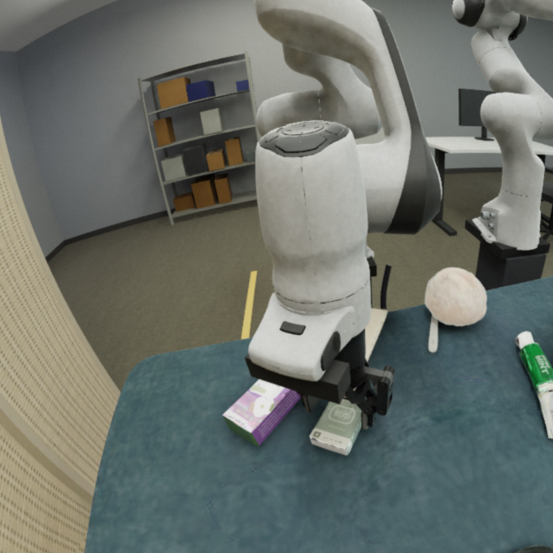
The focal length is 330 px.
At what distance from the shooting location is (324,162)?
21.2 cm

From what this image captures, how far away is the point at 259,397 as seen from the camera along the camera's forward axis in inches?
17.47

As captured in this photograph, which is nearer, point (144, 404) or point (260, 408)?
point (260, 408)

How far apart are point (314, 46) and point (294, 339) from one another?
0.303m

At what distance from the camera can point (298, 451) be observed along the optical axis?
39.1cm

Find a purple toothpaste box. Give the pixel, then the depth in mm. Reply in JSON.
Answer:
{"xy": [262, 417], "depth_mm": 412}

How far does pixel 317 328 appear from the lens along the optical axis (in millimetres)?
257

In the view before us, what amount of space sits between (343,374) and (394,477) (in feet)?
0.643

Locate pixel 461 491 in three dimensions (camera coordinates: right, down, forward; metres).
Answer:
(0.205, 0.250, 0.284)

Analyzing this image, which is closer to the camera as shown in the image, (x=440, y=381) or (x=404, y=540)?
(x=404, y=540)

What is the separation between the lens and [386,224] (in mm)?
313

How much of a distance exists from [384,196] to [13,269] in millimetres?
998

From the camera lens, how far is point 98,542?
298 mm

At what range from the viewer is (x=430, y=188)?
0.280 meters

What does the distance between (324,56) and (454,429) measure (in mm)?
614

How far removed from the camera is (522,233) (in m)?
0.658

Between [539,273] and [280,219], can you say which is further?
[539,273]

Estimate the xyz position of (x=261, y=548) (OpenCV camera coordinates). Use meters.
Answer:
(-0.030, 0.299, 0.284)
